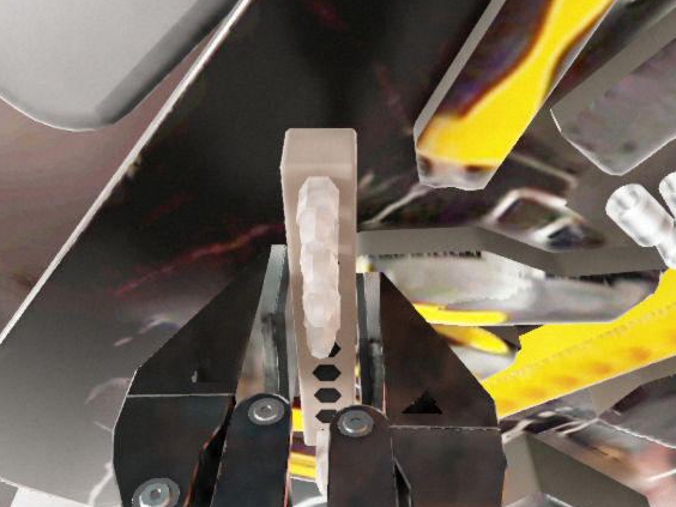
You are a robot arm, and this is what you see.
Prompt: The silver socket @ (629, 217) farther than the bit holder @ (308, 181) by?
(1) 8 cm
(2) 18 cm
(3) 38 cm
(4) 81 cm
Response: 1

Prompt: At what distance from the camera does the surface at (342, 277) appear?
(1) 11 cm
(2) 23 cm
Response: 1

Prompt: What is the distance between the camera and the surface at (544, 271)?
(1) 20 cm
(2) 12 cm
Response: 1

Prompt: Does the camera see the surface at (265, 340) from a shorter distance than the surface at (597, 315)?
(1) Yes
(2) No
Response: 1

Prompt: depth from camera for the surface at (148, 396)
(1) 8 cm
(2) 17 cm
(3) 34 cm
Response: 1

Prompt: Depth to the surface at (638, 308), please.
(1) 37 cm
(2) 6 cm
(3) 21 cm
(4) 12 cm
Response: 3

